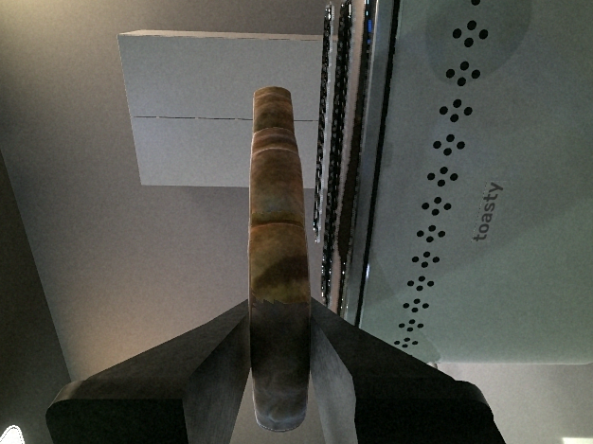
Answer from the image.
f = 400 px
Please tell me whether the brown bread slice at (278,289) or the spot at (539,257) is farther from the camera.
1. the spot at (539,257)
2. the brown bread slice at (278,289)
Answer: 1
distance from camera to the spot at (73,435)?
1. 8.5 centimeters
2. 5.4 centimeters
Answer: 1
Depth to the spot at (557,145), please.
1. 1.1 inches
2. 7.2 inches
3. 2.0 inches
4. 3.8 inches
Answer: 2
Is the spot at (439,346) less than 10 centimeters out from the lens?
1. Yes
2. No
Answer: 2
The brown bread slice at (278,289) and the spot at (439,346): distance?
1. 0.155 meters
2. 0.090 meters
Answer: 1
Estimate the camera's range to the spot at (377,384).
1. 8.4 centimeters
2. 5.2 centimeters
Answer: 1
